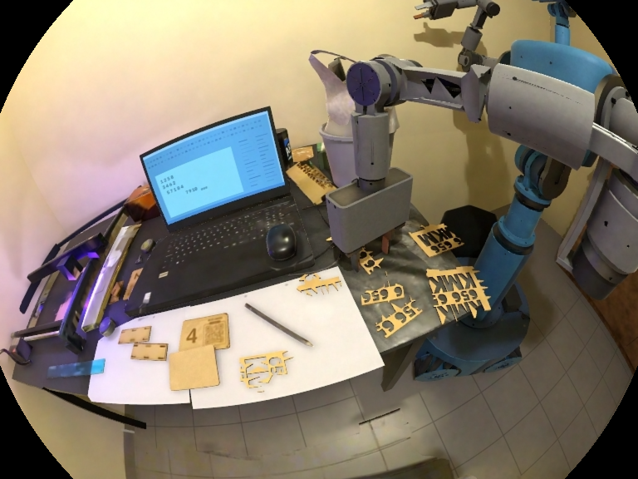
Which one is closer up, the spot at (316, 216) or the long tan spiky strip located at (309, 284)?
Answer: long tan spiky strip located at (309, 284)
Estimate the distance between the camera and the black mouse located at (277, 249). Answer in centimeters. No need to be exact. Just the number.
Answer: 42
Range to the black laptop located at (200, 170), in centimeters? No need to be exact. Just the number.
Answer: 53
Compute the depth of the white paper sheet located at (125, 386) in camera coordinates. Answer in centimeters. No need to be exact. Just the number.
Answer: 27
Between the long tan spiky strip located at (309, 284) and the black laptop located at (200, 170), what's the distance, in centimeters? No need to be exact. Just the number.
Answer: 39
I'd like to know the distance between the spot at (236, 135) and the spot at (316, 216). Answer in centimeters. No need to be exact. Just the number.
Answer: 28
